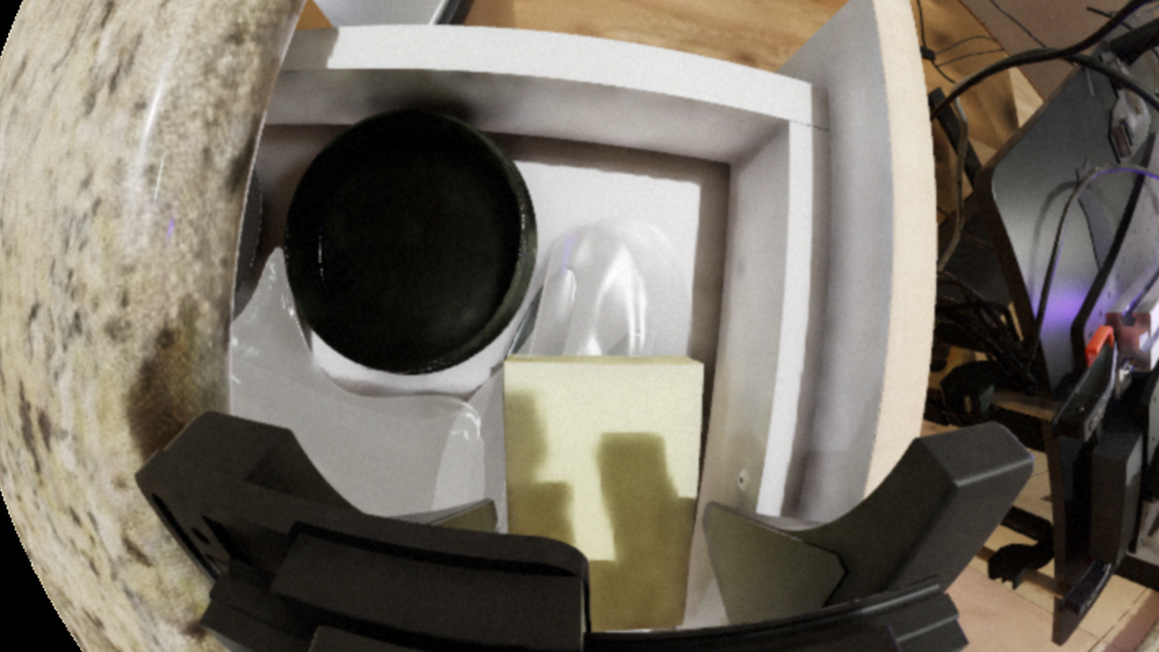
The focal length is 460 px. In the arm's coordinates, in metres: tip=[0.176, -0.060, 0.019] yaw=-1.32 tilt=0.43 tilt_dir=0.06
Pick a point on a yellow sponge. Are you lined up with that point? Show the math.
Yellow sponge: pixel (619, 438)
Going straight down, the gripper lands at: (594, 487)
Offset right in the image ~ 0.006 m
Offset up in the image ~ 0.029 m
Image right, in the arm's axes = (cos(yaw), sin(yaw)) = (cos(-1.32), sin(-1.32)) = (0.248, -0.969)
Image up, in the arm's axes = (-sin(yaw), cos(yaw)) = (0.969, 0.248)
Move = offset right * image right + offset up * image up = 0.006 * (0.248, -0.969) + 0.029 * (0.969, 0.248) = (0.030, 0.001) m
New position = tip + move = (0.176, -0.060) + (0.030, 0.001) = (0.206, -0.059) m
Distance to move = sqrt(0.030**2 + 0.001**2) = 0.030 m
Lined up (within 0.02 m)? 0.030 >= 0.02, so no
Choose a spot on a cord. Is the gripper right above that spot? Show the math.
Cord: pixel (1095, 172)
Going straight down, the gripper lands at: (594, 487)
Offset right in the image ~ 0.324 m
Offset up in the image ~ 0.161 m
Image right, in the arm's axes = (cos(yaw), sin(yaw)) = (cos(-1.32), sin(-1.32)) = (0.248, -0.969)
Image up, in the arm's axes = (-sin(yaw), cos(yaw)) = (0.969, 0.248)
Move = offset right * image right + offset up * image up = 0.324 * (0.248, -0.969) + 0.161 * (0.969, 0.248) = (0.236, -0.274) m
New position = tip + move = (0.176, -0.060) + (0.236, -0.274) = (0.412, -0.334) m
Distance to move = sqrt(0.236**2 + (-0.274)**2) = 0.362 m
Lined up (within 0.02 m)? 0.362 >= 0.02, so no
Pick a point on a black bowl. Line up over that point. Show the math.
Black bowl: pixel (421, 295)
Going straight down, the gripper lands at: (594, 487)
Offset right in the image ~ -0.067 m
Offset up in the image ~ 0.075 m
Image right, in the arm's axes = (cos(yaw), sin(yaw)) = (cos(-1.32), sin(-1.32)) = (0.248, -0.969)
Image up, in the arm's axes = (-sin(yaw), cos(yaw)) = (0.969, 0.248)
Move = offset right * image right + offset up * image up = -0.067 * (0.248, -0.969) + 0.075 * (0.969, 0.248) = (0.056, 0.084) m
New position = tip + move = (0.176, -0.060) + (0.056, 0.084) = (0.232, 0.024) m
Distance to move = sqrt(0.056**2 + 0.084**2) = 0.101 m
Lined up to begin with (within 0.02 m)? 0.101 >= 0.02, so no
